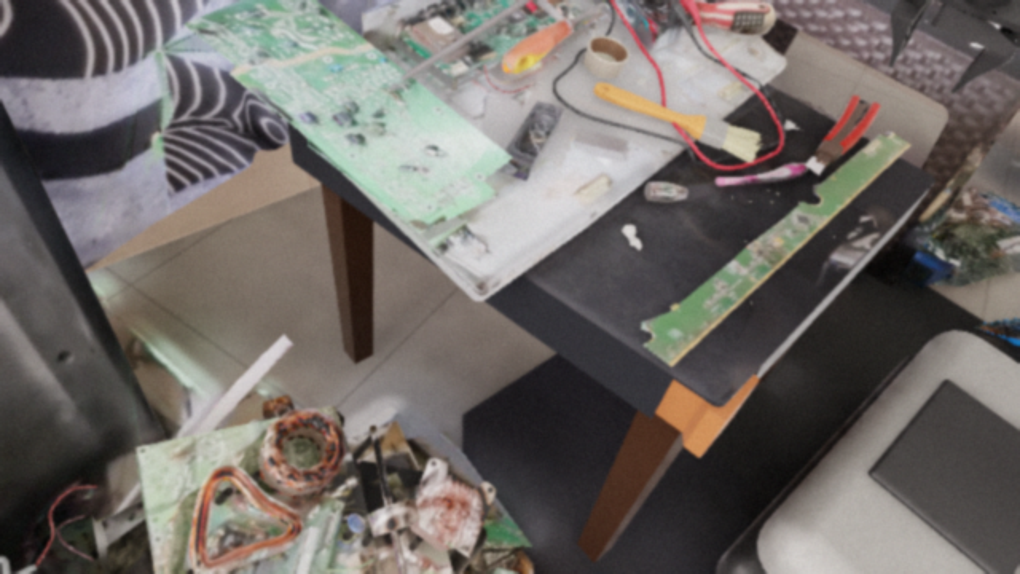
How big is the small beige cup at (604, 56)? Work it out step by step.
True size ≈ 4.5 cm
Endpoints: (586, 47), (624, 66)
Size in the image = √((624 - 586)² + (66 - 47)²) = 42 px
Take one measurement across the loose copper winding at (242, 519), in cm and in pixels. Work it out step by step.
True size ≈ 8.9 cm
Endpoints: (193, 519), (302, 519)
Size in the image = 302 - 193 = 109 px
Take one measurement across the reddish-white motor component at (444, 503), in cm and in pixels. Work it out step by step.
True size ≈ 7.0 cm
Endpoints: (420, 494), (484, 520)
Size in the image = √((484 - 420)² + (520 - 494)²) = 69 px
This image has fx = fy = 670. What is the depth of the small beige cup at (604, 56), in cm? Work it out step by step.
Depth = focal length × true size / size in the image = 670 × 4.5 / 42 = 71.8 cm
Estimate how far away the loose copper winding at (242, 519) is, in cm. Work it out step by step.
Depth = focal length × true size / size in the image = 670 × 8.9 / 109 = 54.7 cm
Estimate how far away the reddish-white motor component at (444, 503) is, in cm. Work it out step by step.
Depth = focal length × true size / size in the image = 670 × 7.0 / 69 = 68.0 cm
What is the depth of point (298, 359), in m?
0.952
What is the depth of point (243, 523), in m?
0.601
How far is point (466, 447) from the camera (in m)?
0.890
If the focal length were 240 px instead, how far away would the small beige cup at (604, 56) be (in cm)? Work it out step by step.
Depth = focal length × true size / size in the image = 240 × 4.5 / 42 = 25.7 cm
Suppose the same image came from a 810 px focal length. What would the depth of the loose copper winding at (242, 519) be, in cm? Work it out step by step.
Depth = focal length × true size / size in the image = 810 × 8.9 / 109 = 66.1 cm
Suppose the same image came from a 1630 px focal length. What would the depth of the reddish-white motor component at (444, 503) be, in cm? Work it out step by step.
Depth = focal length × true size / size in the image = 1630 × 7.0 / 69 = 165.4 cm
